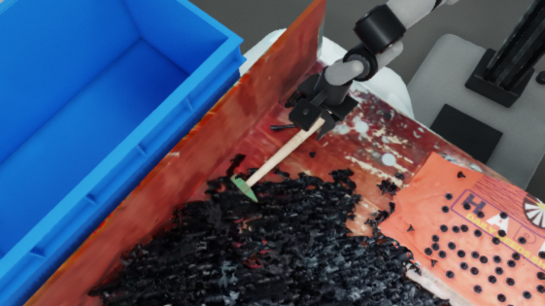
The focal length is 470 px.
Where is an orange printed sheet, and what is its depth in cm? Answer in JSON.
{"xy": [413, 206], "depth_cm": 89.6}
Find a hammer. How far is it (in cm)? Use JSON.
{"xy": [242, 185], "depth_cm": 95.3}
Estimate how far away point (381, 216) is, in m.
0.907
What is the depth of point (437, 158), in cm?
93.0
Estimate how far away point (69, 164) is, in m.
1.087
